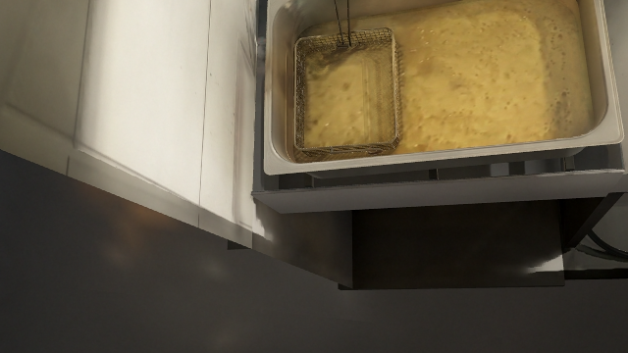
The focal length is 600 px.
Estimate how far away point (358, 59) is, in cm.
106.3
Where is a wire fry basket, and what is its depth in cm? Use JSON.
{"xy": [374, 153], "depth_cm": 95.6}
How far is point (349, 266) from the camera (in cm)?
193.2
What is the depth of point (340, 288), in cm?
196.2
